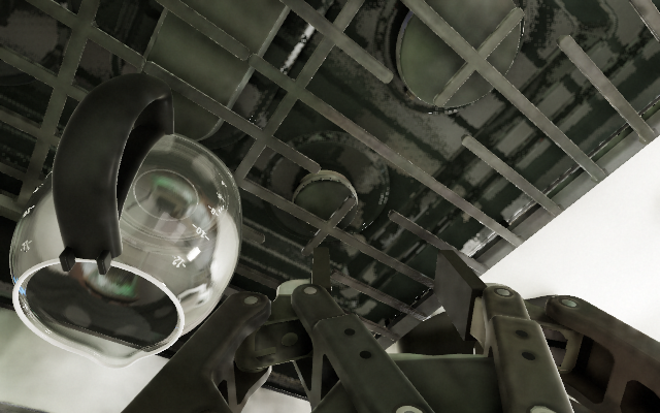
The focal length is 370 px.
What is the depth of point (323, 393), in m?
0.10
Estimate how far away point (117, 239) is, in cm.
20.2
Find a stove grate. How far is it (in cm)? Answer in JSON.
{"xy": [333, 32], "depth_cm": 27.3}
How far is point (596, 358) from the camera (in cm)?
11.3
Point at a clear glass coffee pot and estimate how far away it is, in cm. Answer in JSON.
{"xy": [164, 245], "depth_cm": 22.4}
